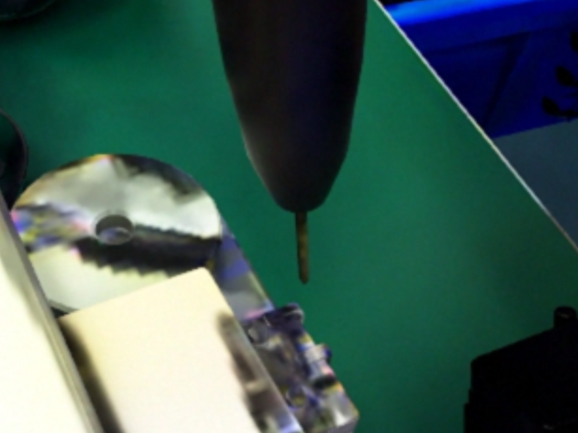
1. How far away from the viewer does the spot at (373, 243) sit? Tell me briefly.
Close to 0.342 metres.
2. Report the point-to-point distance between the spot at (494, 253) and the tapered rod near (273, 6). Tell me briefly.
Looks like 0.222 metres.
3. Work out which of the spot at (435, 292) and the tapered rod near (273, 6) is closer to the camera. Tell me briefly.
The tapered rod near (273, 6) is the nearer one.
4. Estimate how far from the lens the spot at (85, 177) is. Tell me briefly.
That's 0.227 metres.
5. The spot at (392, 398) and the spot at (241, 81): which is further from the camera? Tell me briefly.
The spot at (392, 398) is further.
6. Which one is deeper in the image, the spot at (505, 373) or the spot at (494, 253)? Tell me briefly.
Looks like the spot at (494, 253).
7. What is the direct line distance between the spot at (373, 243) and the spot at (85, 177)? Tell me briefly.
Straight line: 0.146 metres.
